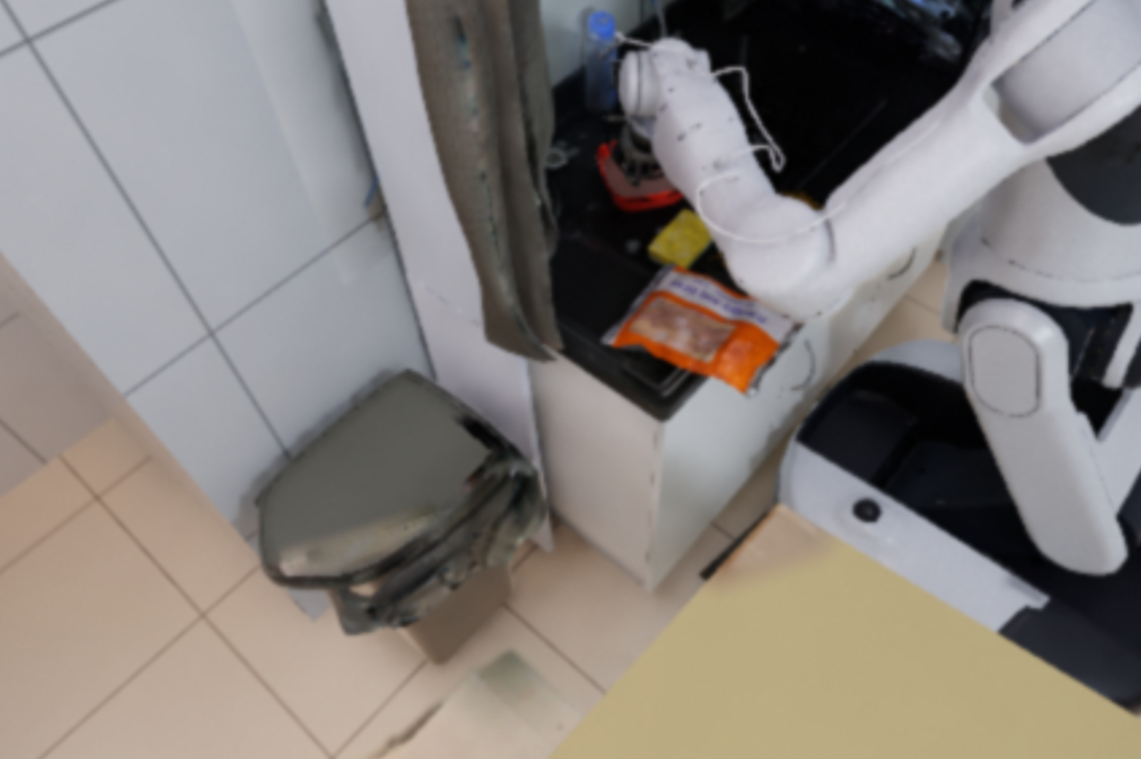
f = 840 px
Prompt: Between the gray towel at pixel column 474, row 74 and the grey bin at pixel column 426, row 569, how far is it?
Response: 30 inches.

Prompt: The grey bin or the gray towel: which one is farther away from the camera?
Response: The grey bin.

Prompt: Is the grey bin small enough across to fit a 30 inches opening?
Response: Yes.

